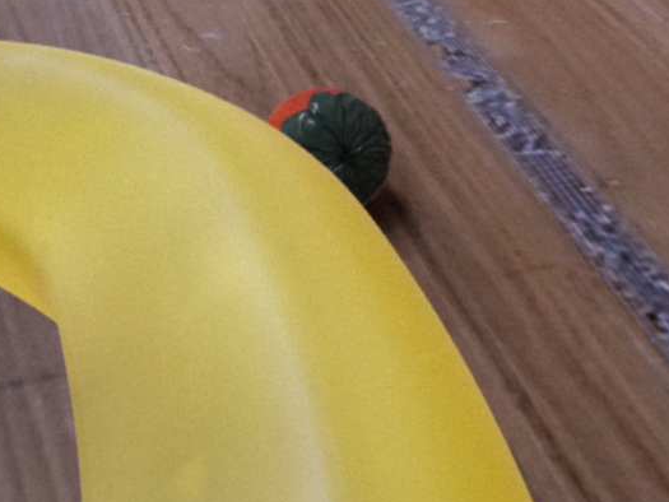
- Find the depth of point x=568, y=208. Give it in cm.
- 38.2 cm
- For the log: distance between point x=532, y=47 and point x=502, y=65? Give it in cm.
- 2.1 cm
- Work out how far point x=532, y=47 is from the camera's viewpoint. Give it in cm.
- 46.8 cm
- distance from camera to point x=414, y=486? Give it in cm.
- 8.3 cm
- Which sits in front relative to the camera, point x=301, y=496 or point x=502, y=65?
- point x=301, y=496
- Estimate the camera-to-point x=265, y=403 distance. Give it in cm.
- 8.8 cm
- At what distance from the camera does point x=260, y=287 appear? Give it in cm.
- 9.7 cm
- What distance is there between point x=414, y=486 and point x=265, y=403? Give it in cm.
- 1.3 cm
